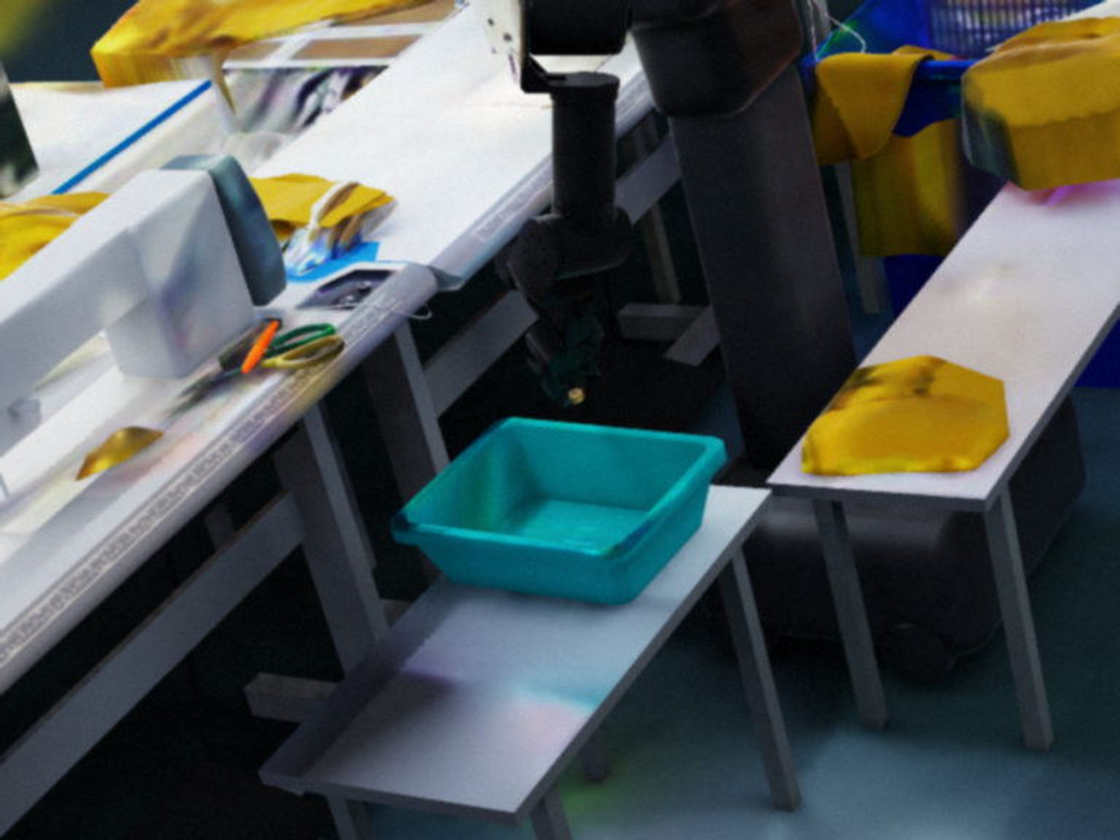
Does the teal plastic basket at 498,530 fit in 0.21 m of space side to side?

nope

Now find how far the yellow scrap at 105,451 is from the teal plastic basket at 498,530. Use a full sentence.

The vector from the teal plastic basket at 498,530 to the yellow scrap at 105,451 has a length of 0.54 m.

